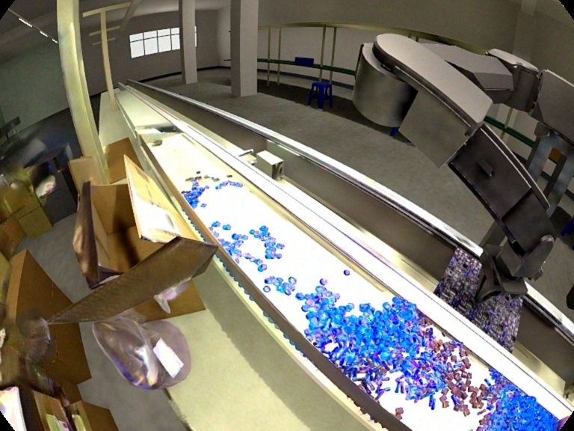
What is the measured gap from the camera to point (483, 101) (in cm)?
19.2

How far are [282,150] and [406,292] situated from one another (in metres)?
0.609

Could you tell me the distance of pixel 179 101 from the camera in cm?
145.0

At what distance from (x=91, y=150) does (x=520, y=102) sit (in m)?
1.203

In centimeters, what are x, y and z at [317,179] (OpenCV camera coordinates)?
(9.4, -11.3, 73.3)

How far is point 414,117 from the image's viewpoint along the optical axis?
246 millimetres

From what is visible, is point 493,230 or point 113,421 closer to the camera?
point 493,230

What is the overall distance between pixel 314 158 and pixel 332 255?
397mm

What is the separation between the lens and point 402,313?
0.317 metres

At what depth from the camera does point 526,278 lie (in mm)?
1242

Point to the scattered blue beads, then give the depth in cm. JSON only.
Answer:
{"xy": [269, 251], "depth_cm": 41.0}

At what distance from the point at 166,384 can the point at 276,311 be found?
0.879ft

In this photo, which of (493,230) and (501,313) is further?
(493,230)

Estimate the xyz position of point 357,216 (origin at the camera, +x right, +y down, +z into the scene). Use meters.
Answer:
(0.202, 0.003, 0.666)

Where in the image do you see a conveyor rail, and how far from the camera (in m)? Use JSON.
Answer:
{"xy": [362, 202], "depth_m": 0.626}

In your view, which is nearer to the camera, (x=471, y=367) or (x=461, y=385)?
(x=461, y=385)

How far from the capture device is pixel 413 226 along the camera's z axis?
1.715 ft

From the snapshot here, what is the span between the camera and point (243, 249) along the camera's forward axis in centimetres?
42.0

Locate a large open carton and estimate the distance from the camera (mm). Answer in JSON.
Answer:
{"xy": [146, 261], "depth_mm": 234}

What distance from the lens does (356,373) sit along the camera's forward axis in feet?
0.829
